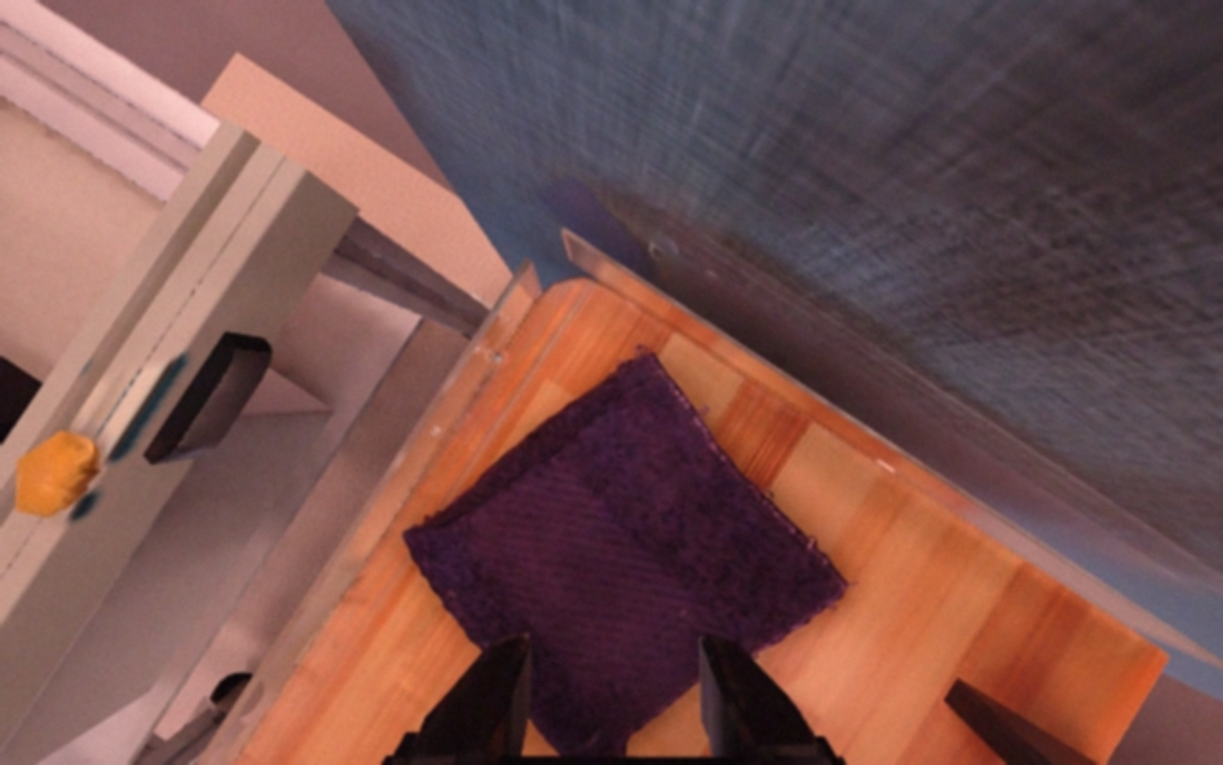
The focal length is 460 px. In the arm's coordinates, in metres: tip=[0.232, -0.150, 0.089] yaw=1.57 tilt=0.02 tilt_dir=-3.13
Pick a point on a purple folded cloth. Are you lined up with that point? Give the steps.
Purple folded cloth: pixel (562, 565)
Spot straight below the gripper: (614, 632)
Offset right in the image ~ -0.018 m
Offset up in the image ~ 0.022 m
Image right, in the arm's axes = (cos(yaw), sin(yaw)) = (cos(1.57), sin(1.57)) = (0.001, 1.000)
Image up, in the arm's axes = (-sin(yaw), cos(yaw)) = (-1.000, 0.001)
Move = offset right * image right + offset up * image up = -0.018 * (0.001, 1.000) + 0.022 * (-1.000, 0.001) = (-0.022, -0.018) m
Target = tip + move = (0.232, -0.150) + (-0.022, -0.018) = (0.210, -0.168) m
Distance to move = sqrt((-0.022)**2 + (-0.018)**2) = 0.028 m
Lined up (within 0.02 m)? 0.028 >= 0.02, so no
